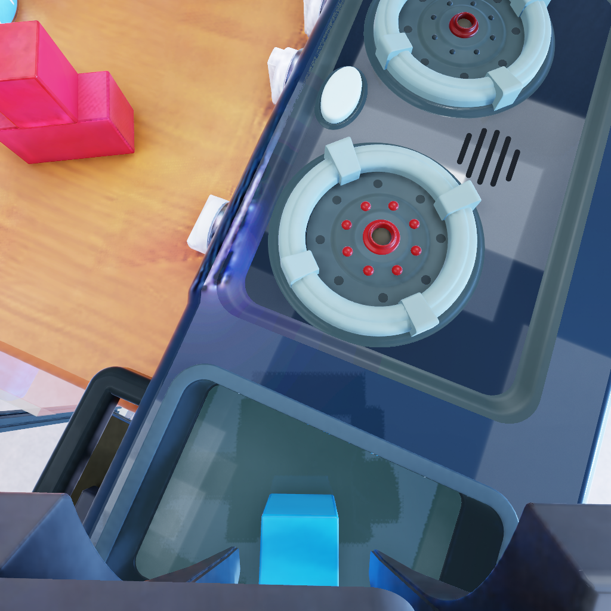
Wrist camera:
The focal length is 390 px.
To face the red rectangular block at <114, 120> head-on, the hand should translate 9.9 cm left and 15.9 cm up.
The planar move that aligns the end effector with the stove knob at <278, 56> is 1.6 cm left and 18.9 cm up.
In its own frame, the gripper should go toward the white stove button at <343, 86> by 1.6 cm right and 17.0 cm up.
